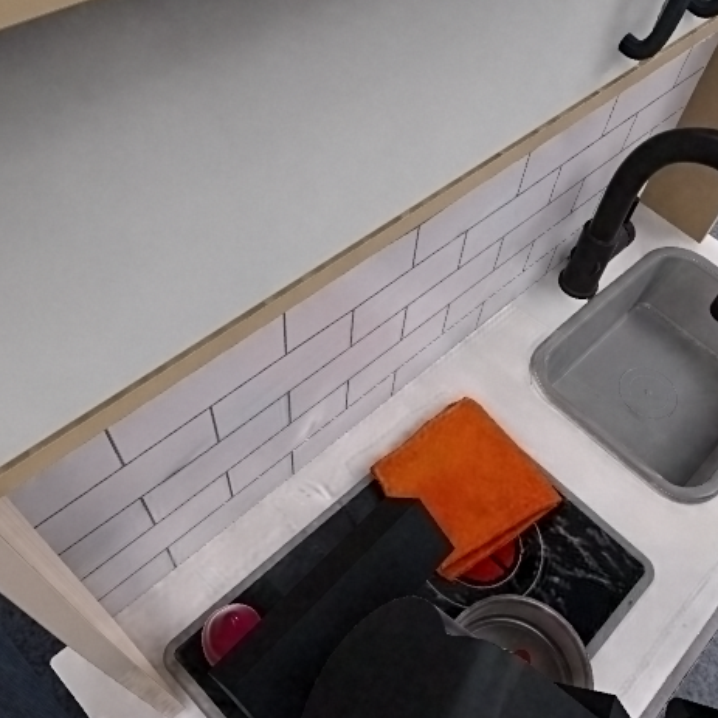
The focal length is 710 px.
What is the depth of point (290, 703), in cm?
22.9
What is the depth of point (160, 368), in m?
0.20
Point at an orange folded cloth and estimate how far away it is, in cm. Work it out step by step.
Location: (438, 461)
Opposite edges: (419, 428), (506, 544)
Apparent span = sqrt((506 - 419)^2 + (544 - 428)^2) = 145 px
True span: about 10.5 cm
Distance from the camera = focal length * true span / apparent span = 710 * 10.5 / 145 = 51.4 cm
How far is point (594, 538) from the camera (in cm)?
50.9
